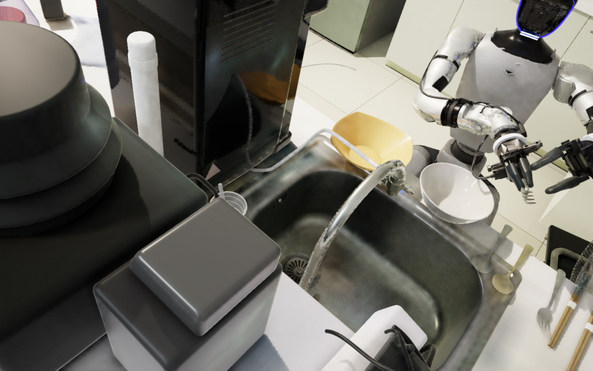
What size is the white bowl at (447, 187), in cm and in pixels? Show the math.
Actual span ~ 16.4 cm
Edge pixels: (420, 182), (493, 207)
Span in pixels = sqrt((493 - 420)**2 + (207 - 182)**2) = 77 px
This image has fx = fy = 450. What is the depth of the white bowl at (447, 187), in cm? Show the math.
Distance = focal length * actual span / span in pixels = 450 * 16.4 / 77 = 95.8 cm
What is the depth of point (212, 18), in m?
0.637
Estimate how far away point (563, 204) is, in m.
2.020
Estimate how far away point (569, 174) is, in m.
2.330
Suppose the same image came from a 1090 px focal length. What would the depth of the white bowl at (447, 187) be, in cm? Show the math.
Distance = focal length * actual span / span in pixels = 1090 * 16.4 / 77 = 232.2 cm
